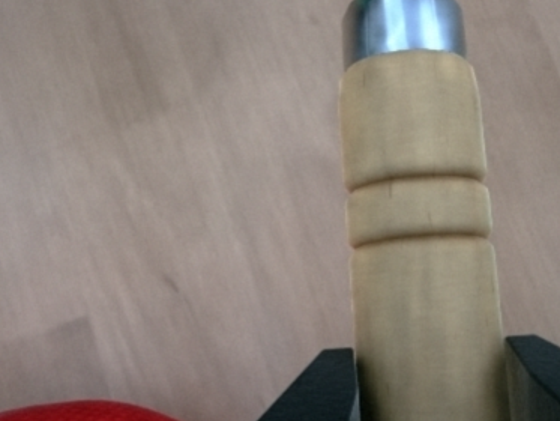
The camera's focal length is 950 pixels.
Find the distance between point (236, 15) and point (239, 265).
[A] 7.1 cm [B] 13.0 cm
A
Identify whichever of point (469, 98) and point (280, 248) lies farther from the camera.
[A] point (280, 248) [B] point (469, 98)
A
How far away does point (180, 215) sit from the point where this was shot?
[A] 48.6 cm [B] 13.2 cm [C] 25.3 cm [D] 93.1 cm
C
